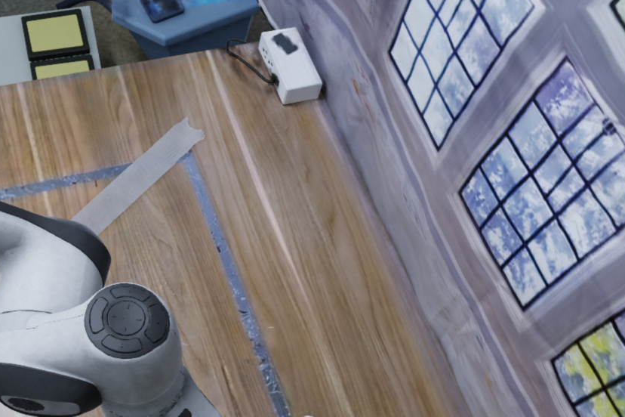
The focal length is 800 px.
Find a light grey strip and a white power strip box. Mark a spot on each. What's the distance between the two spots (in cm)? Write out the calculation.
Light grey strip: pixel (90, 215), depth: about 127.6 cm
White power strip box: pixel (279, 51), depth: about 144.2 cm
Offset across the image: about 42.4 cm
Depth offset = 144.2 - 127.6 = 16.6 cm
Straight-line distance = sqrt(offset across the image^2 + depth offset^2) = sqrt(42.4^2 + 16.6^2) = 45.5 cm
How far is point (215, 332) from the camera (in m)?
1.205
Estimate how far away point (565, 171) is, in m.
0.830
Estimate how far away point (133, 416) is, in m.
0.748
